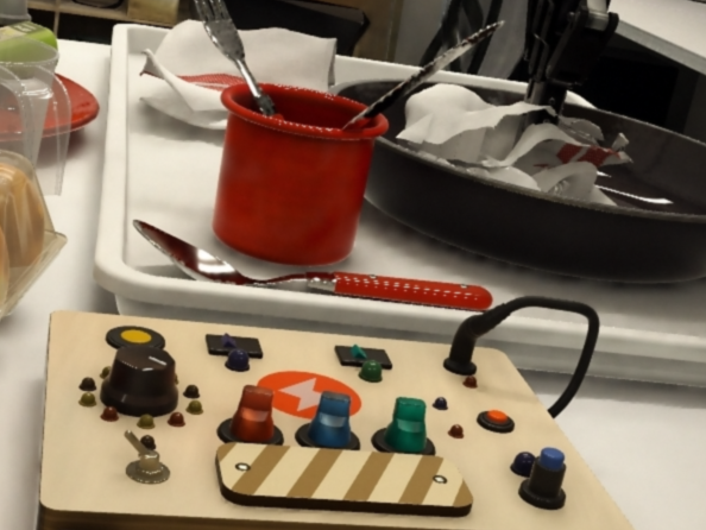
**Question:** Give an estimate of the distance between the fork near (224, 43) and the red handled spoon near (216, 270).
**Answer:** Approximately 14.4 cm

**Question:** Work out how far the red mug near (319, 188) is from the camera's viewpoint.
**Answer:** Approximately 64.1 cm

**Question:** is the fork near (224, 43) more distant from the lens than the spot at pixel (216, 408)
True or false?
**Answer:** True

**Question:** In this photo, does the red handled spoon near (216, 270) lie less than 40 cm from the point the shot was taken from? True or false?
**Answer:** False

